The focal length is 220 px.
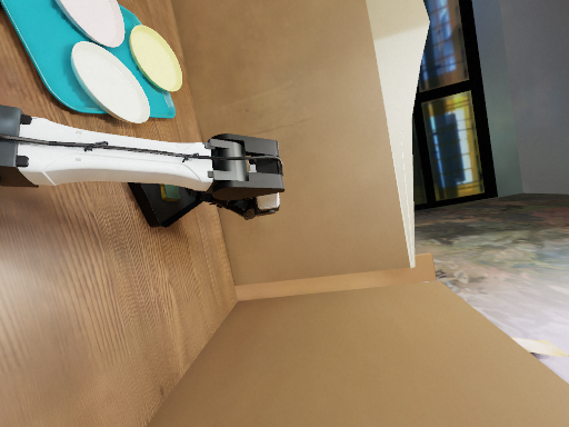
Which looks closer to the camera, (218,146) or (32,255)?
(218,146)

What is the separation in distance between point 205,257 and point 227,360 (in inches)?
13.84

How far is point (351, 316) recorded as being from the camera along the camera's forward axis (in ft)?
2.44

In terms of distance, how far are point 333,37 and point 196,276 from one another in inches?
40.69

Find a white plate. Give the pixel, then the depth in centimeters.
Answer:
[127,91], 59.4 centimeters

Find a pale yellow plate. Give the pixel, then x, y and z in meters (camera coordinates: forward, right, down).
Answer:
[142, 41], at (0.690, -0.445, -0.539)

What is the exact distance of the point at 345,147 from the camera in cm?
88.0

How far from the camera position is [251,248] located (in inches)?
39.01

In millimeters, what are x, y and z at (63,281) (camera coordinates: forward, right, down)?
(394, -395, 122)

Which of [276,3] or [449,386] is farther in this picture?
[276,3]

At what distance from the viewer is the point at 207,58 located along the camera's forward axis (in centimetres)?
95.2

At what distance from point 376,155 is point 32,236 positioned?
962 mm

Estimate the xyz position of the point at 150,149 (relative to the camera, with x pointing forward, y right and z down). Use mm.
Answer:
(282, -172, -82)

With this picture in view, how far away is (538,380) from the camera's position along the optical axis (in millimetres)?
425

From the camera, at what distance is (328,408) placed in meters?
0.45

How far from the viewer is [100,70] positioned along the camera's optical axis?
0.53 m

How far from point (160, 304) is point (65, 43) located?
632 mm

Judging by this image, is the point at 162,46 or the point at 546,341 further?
the point at 162,46

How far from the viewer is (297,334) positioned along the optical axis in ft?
2.31
